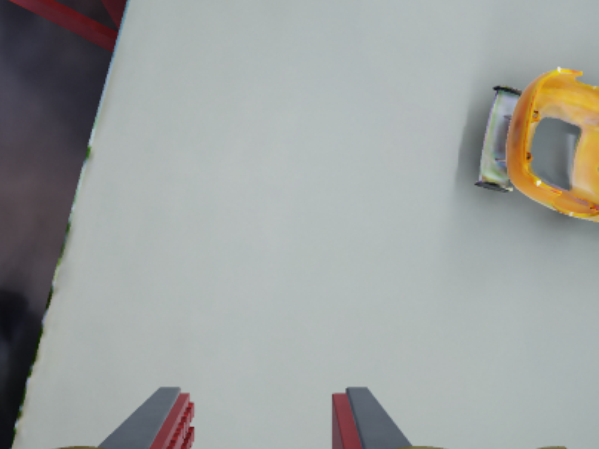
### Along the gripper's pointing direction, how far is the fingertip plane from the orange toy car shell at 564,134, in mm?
~188 millimeters

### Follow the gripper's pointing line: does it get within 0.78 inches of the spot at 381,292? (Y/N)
N

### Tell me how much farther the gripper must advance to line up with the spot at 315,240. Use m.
~0.196 meters

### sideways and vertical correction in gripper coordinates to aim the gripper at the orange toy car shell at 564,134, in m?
0.120 meters to the right, then 0.077 meters up

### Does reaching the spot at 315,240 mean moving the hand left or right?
right

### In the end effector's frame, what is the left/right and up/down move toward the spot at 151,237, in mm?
54 millimeters to the left, then 33 millimeters up

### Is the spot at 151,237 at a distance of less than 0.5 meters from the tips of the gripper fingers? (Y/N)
Y

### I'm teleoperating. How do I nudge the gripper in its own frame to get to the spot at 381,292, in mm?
44 millimeters to the right, then 10 millimeters up, then 191 millimeters forward

